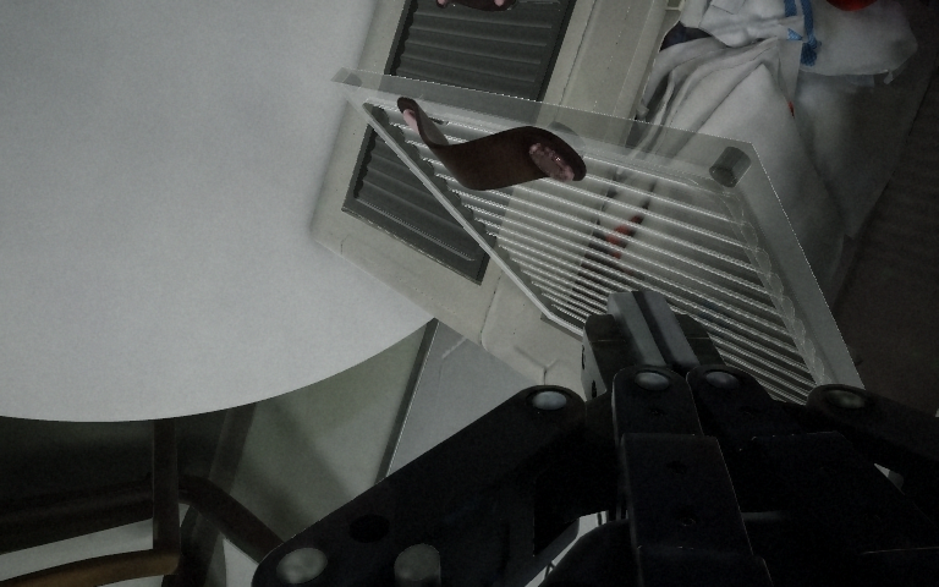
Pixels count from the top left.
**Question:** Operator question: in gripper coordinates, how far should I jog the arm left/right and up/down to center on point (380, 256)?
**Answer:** To line the gripper up with point (380, 256) in its own frame, it should move 99 millimeters to the left and 122 millimeters down.

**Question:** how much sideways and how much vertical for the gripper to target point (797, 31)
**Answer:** To center point (797, 31) on the tool axis, the gripper moves 163 millimeters to the right and 48 millimeters up.

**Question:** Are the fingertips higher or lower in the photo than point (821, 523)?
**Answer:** In the photo, the fingertips appear higher than point (821, 523).

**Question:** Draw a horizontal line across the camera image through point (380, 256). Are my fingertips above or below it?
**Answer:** The fingertips appear below point (380, 256) in the camera image.

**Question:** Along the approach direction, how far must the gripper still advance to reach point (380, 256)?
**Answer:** The approach depth from the fingertips to point (380, 256) is about 391 millimeters.

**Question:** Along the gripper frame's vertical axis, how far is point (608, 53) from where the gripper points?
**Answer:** The TCP, moving up or down in the tool frame to center on point (608, 53), needs to go 37 millimeters up.

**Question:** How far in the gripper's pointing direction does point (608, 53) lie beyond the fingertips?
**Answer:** The remaining forward travel before the fingers are even with point (608, 53) is 288 millimeters.

